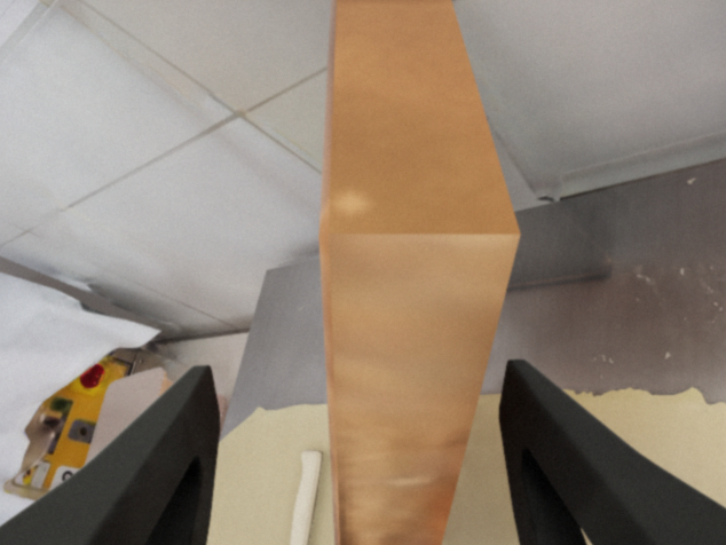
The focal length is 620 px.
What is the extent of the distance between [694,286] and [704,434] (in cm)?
9.1

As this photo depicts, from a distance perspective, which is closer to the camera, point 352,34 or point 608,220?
point 352,34

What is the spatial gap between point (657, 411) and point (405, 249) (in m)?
0.356

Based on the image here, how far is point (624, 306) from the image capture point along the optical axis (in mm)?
409

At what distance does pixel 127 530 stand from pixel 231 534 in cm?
56.2

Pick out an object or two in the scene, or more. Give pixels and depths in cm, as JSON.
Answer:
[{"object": "wooden mould board", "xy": [433, 147], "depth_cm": 7.1}, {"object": "white handled knife", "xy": [304, 521], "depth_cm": 50.9}]

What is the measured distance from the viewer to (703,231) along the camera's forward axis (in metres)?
0.393

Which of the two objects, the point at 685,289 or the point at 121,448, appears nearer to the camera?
the point at 121,448

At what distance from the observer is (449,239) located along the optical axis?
0.061 metres

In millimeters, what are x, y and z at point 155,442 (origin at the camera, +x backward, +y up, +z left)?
(-79, -21, 26)

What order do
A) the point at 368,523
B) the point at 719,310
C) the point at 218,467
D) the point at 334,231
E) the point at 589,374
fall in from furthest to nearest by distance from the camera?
1. the point at 218,467
2. the point at 589,374
3. the point at 719,310
4. the point at 368,523
5. the point at 334,231

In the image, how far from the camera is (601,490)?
2.75 inches

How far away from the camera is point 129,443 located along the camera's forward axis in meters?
0.078

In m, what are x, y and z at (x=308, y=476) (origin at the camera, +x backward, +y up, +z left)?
(-0.526, -0.172, 0.046)

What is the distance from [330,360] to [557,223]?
429 mm

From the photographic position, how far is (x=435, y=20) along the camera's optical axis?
9.6cm

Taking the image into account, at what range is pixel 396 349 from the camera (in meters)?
0.074

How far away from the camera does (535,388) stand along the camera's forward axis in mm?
93
